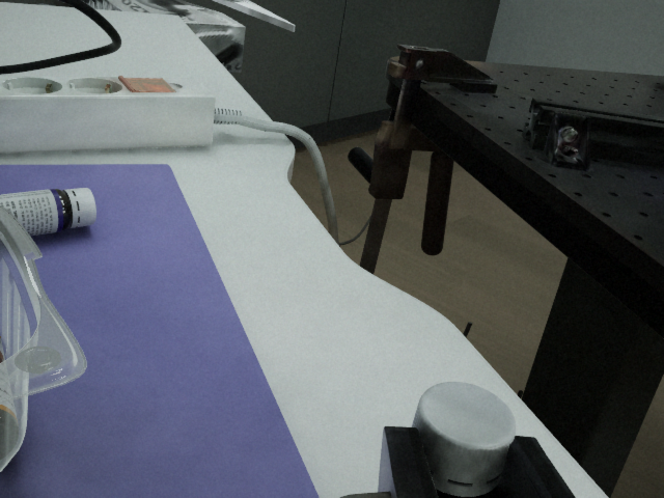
[request] distance from camera to the white power strip near (x=110, y=109)? Use cm.
[reply] I'd estimate 52.8cm.
[request] how far away is point (x=555, y=201) from the camera in this shot
Use cm.
[reply] 50.1cm or so.
[request] Tell me the distance between point (x=555, y=201) and the white power strip near (x=110, y=109). Use cm.
[reply] 31.3cm
[request] For this image, determine the depth of point (x=170, y=497). Use cm.
[reply] 26.4cm, roughly.
[request] What distance separates point (x=122, y=379) from point (x=604, y=258)? Use cm.
[reply] approx 30.0cm
[request] Is point (x=604, y=258) in front of point (x=122, y=379), as seen from the camera? Write 1 for yes and 0 for no.
[reply] 0
[request] Is point (x=569, y=327) out past 100cm from the camera? Write 1 for yes and 0 for no.
[reply] 0
